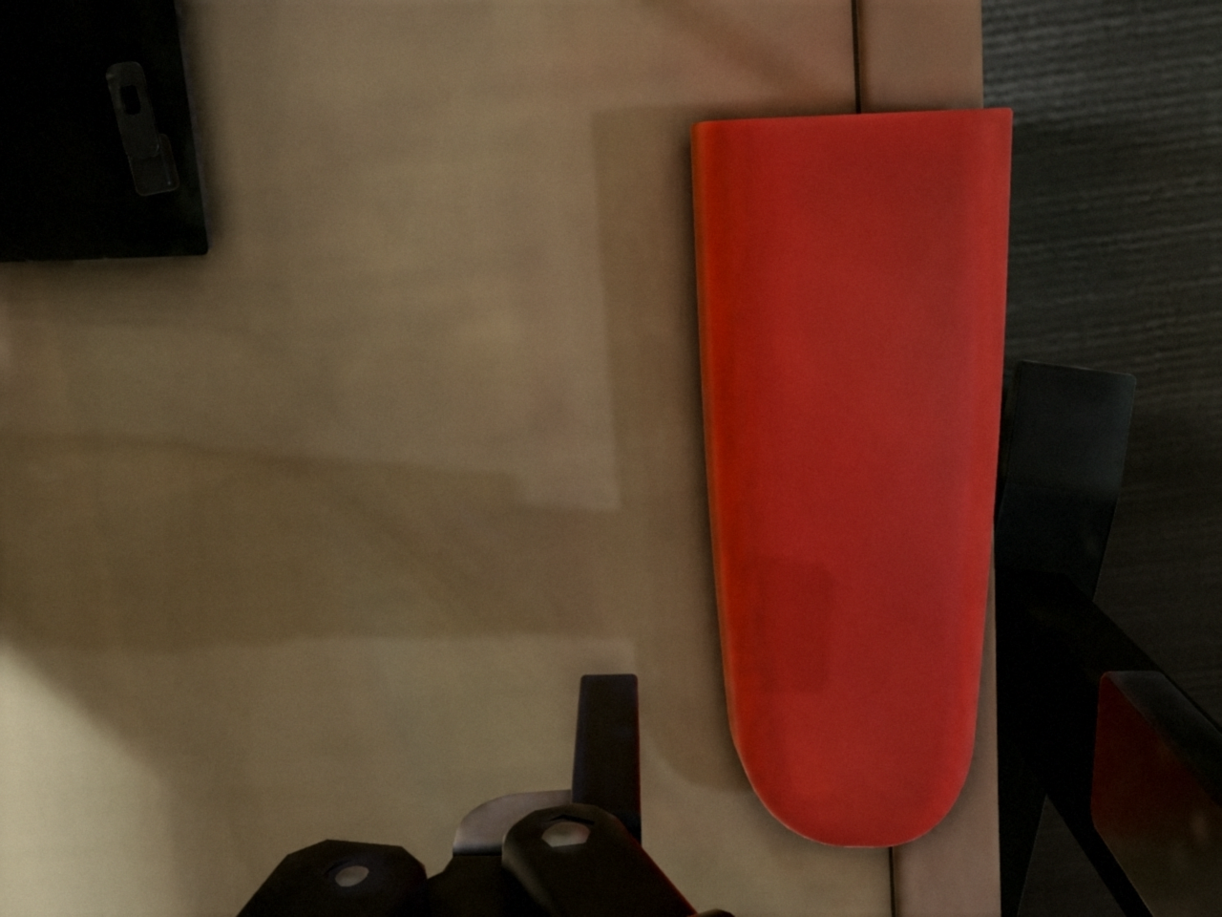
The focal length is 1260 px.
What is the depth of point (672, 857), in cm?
22.5
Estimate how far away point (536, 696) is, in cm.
21.8
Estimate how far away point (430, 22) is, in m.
0.19
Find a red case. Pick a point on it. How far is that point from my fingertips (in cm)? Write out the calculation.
Where the fingertips would meet: at (860, 732), depth: about 16.6 cm
Red case: at (833, 631), depth: about 19.3 cm
Ahead = object depth - fingertip depth = 19.3 - 16.6 = 2.7 cm
Right of the fingertips: about 0.1 cm
Down from the fingertips: about -1.0 cm
Distance = sqrt(ahead^2 + right^2 + down^2) = sqrt(2.7^2 + 0.1^2 + (-1.0)^2) = 2.9 cm
